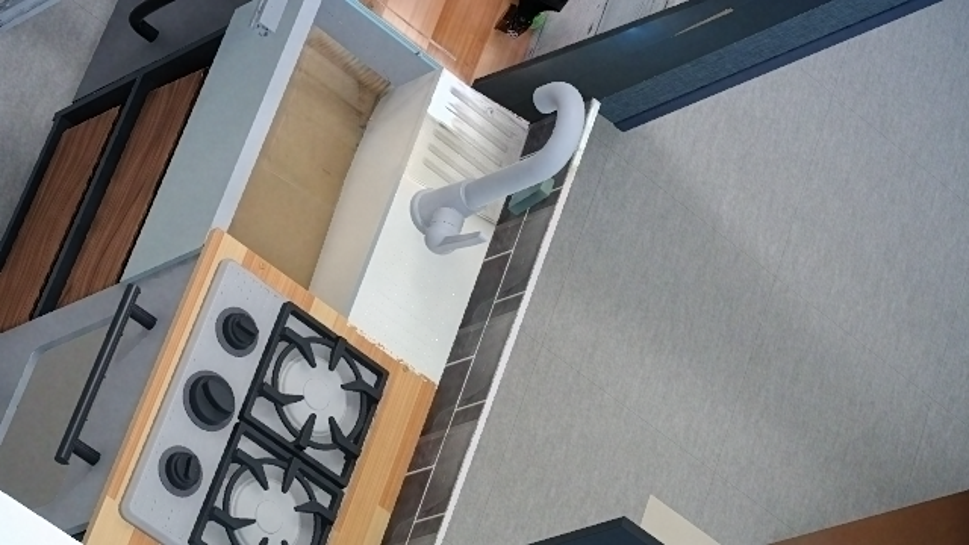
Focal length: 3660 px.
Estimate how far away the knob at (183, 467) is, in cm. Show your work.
Physical span ≈ 3.6 cm
Endpoints: (183, 451), (183, 490)
Span in pixels = 490 - 451 = 39 px
Distance from the camera = focal length × physical span / span in pixels = 3660 × 3.6 / 39 = 337.8 cm
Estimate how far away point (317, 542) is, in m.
3.431
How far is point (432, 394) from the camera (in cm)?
359.8
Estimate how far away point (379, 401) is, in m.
3.515
